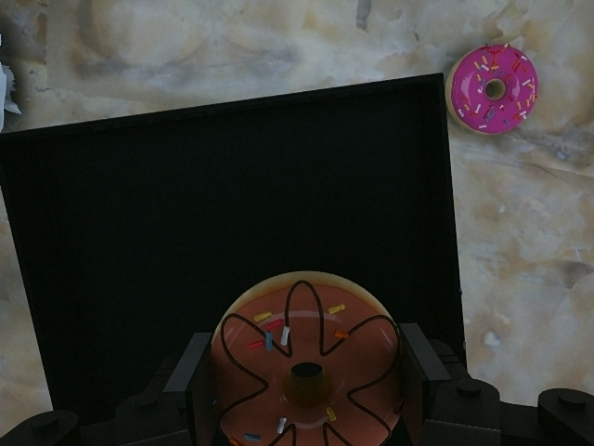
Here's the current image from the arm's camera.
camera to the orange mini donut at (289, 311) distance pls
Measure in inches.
About 5.1 in.
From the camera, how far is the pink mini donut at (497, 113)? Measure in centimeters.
About 31.9 cm.
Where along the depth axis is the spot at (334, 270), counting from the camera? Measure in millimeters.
About 208 mm.
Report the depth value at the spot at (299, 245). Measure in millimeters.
About 206 mm.
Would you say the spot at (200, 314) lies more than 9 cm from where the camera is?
Yep.
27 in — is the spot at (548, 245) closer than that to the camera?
Yep.
